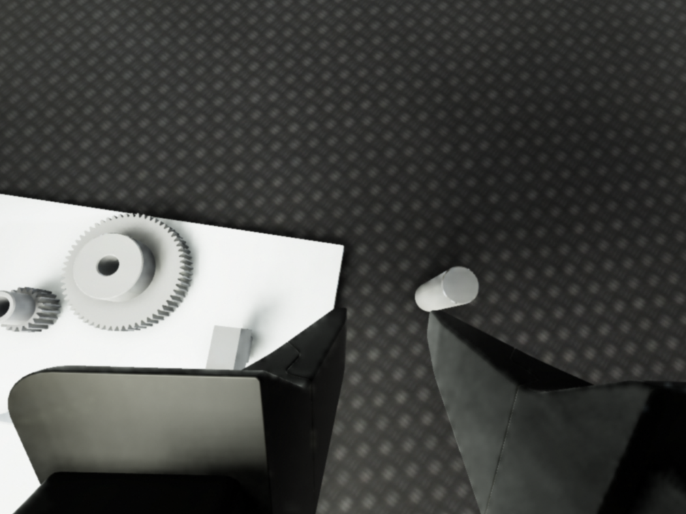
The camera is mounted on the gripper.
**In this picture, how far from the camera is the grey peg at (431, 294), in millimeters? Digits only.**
145

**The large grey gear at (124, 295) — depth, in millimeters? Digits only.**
160

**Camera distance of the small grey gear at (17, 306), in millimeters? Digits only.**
159

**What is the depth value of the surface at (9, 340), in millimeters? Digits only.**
174

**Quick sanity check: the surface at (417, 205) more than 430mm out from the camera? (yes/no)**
No.

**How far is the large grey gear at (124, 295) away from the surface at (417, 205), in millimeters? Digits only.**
163

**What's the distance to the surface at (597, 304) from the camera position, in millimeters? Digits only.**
172

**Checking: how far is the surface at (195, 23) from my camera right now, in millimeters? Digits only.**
233

